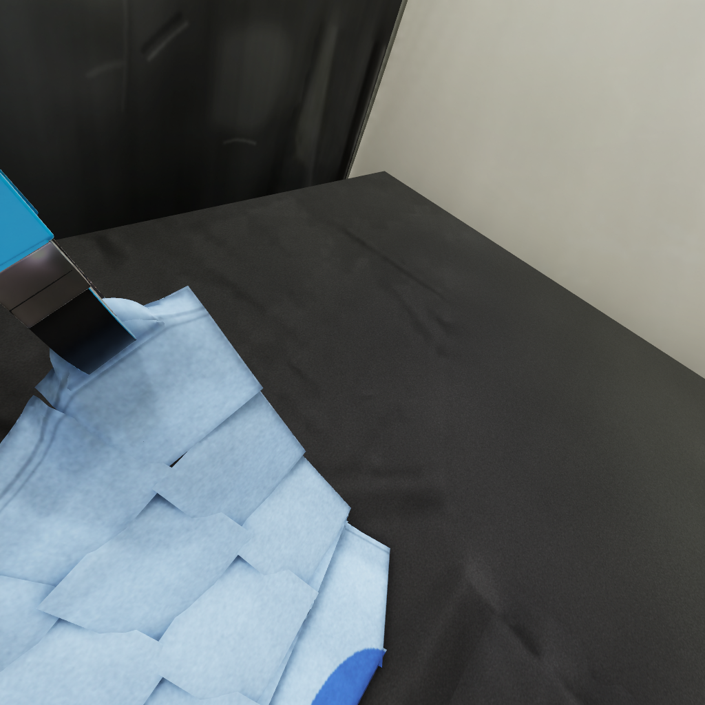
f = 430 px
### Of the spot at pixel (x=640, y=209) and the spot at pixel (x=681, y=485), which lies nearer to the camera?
spot at pixel (x=681, y=485)

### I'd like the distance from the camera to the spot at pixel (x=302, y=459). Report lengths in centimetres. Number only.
32.7

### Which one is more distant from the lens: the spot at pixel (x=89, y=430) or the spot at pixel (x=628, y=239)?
spot at pixel (x=628, y=239)

